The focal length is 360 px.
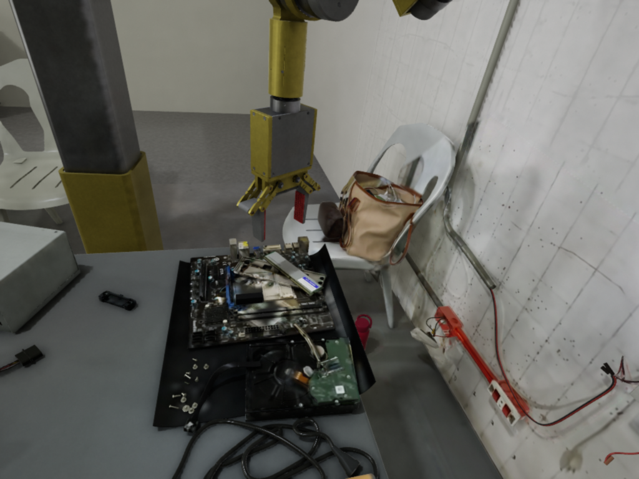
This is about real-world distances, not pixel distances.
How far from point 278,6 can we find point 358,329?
109.9cm

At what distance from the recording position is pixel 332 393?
454mm

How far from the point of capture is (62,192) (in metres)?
1.419

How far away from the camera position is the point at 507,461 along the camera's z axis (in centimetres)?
107.0

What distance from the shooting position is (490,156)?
3.570ft

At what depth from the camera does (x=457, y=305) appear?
1273 mm

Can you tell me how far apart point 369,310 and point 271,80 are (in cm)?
131.4

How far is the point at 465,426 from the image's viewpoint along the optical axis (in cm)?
122.4

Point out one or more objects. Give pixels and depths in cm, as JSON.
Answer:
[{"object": "black power cord", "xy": [345, 458], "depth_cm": 40.3}, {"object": "black cable", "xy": [190, 427], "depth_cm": 41.6}, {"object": "ram stick", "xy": [281, 266], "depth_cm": 65.2}, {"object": "beige handbag", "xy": [378, 229], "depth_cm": 123.6}]

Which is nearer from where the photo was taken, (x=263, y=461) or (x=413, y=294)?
(x=263, y=461)

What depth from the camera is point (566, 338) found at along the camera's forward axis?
0.867 m

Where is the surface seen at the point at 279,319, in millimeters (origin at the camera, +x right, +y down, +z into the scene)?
(-63, 127, 570)

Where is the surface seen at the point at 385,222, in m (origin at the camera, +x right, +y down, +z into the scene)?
(0.226, -0.057, 1.230)

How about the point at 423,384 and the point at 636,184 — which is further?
the point at 423,384

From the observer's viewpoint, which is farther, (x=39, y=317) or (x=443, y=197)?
(x=443, y=197)

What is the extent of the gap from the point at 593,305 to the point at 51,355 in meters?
1.027

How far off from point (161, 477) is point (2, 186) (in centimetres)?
156.8

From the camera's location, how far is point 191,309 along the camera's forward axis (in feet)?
1.870
